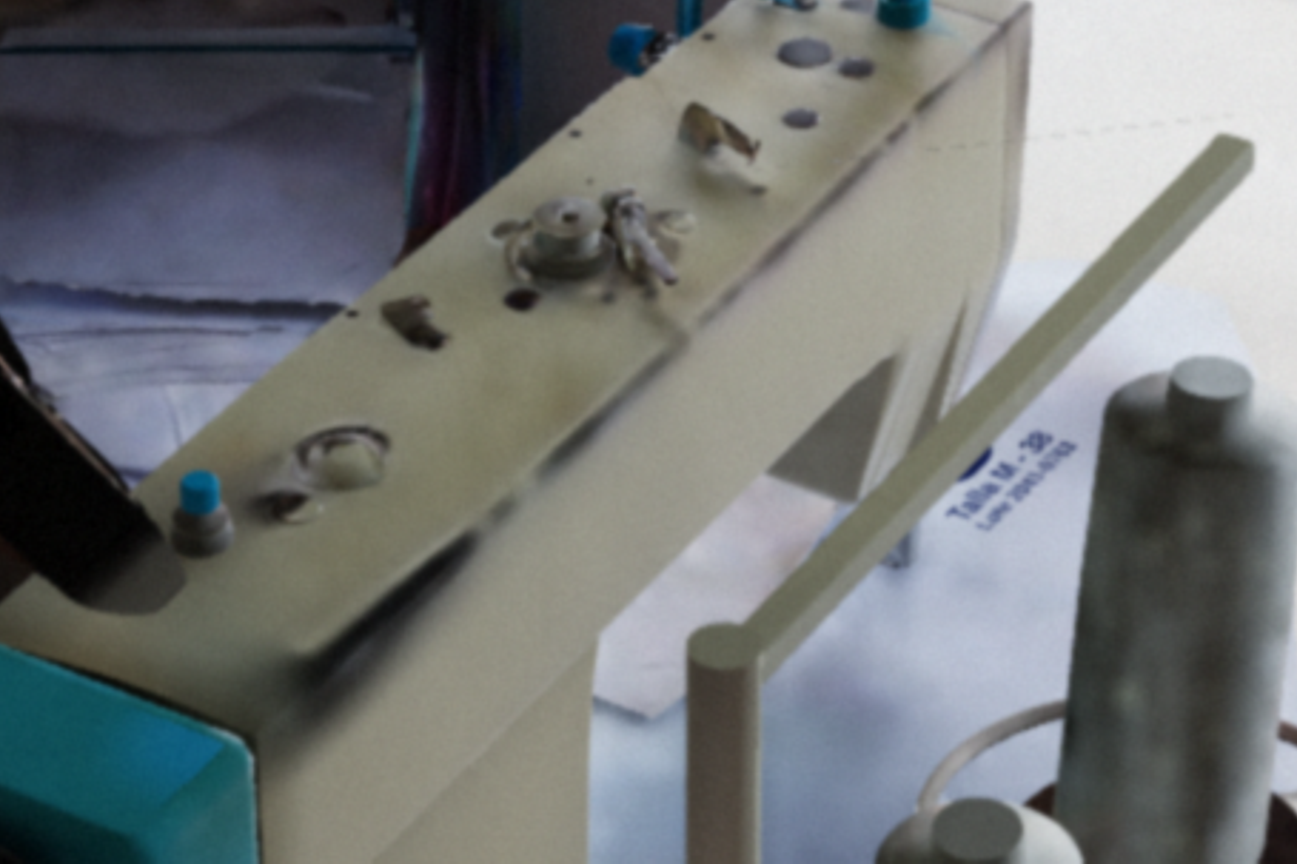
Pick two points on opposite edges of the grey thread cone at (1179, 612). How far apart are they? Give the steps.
Physical span ≈ 5.3 cm
Opposite edges: (1078, 601), (1291, 626)
Apparent span = √((1291 − 1078)² + (626 − 601)²) = 214 px
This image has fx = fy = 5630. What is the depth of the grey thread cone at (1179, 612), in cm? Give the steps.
Distance = focal length × physical span ÷ apparent span = 5630 × 5.3 ÷ 214 = 139.4 cm
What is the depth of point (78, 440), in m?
1.292
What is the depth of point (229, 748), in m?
1.506
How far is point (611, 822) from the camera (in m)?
1.824
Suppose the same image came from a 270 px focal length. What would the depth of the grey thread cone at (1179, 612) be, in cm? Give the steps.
Distance = focal length × physical span ÷ apparent span = 270 × 5.3 ÷ 214 = 6.7 cm
